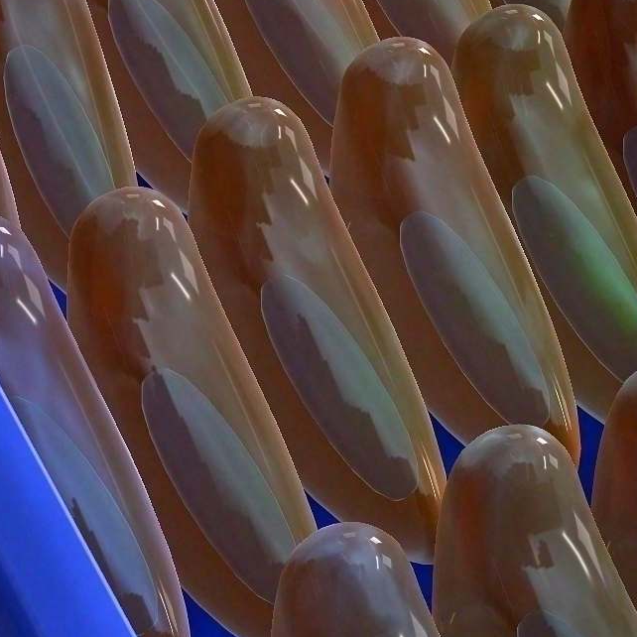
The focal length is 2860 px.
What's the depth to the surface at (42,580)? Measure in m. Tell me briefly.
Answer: Maybe 0.437 metres.
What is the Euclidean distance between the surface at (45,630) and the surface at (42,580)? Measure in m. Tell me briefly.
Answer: Looks like 0.009 metres.
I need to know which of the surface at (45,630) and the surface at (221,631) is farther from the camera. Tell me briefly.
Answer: The surface at (221,631) is more distant.
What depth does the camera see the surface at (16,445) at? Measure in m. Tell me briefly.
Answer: That's 0.454 metres.
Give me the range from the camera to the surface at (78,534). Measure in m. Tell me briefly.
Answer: Estimated at 0.445 metres.
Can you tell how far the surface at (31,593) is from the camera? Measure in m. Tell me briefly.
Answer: Depth: 0.435 metres.
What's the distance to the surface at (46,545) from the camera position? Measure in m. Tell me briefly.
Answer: I'd say 0.442 metres.
